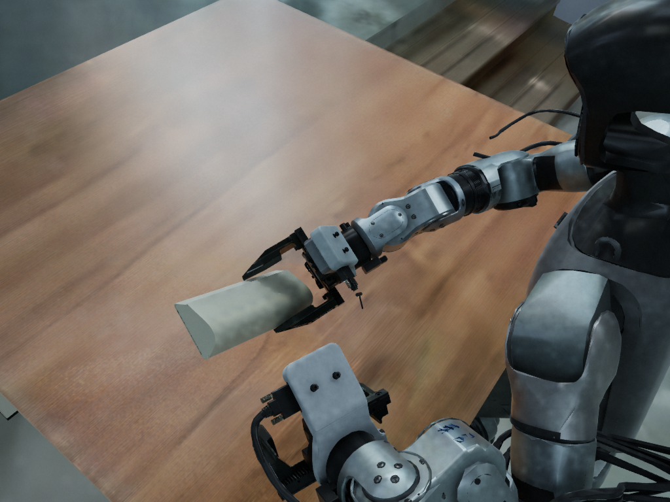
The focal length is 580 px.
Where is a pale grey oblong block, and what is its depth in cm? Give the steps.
Location: (279, 290)
Opposite edges: (235, 283), (259, 335)
Size in the image = √((259 − 235)² + (335 − 283)²) = 57 px
True size ≈ 6.6 cm
Depth = focal length × true size ÷ size in the image = 580 × 6.6 ÷ 57 = 67.2 cm
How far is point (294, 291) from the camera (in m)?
0.691
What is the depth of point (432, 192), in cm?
69.1
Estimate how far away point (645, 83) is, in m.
0.403
